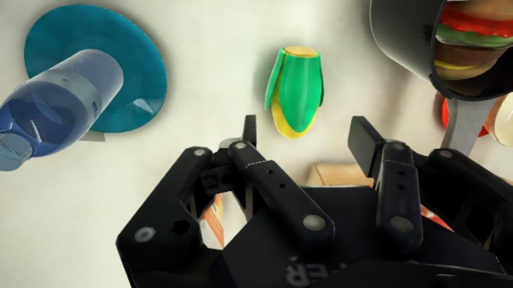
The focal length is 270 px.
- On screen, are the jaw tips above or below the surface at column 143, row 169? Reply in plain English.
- In the photo, the jaw tips are above the surface at column 143, row 169.
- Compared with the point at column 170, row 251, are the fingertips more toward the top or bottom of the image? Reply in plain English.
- The fingertips are nearer the top of the image than the point at column 170, row 251.
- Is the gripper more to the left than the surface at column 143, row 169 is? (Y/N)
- N
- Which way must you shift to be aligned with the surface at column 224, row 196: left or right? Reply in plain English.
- To line up with the surface at column 224, row 196, the gripper must shift left.
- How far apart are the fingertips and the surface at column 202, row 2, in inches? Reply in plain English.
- Distance from the claw tips to the surface at column 202, row 2 is estimated at 4.7 inches.
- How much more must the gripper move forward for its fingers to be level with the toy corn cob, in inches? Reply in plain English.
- The toy corn cob lies ahead of the gripper tips, along the gripper axis, by 1.5 inches.
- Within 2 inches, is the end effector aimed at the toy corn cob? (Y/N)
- Y
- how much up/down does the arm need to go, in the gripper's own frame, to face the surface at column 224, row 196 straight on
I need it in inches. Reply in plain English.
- To bring the jaws onto the surface at column 224, row 196 vertically in the wrist view, the gripper should travel 4.7 inches down.
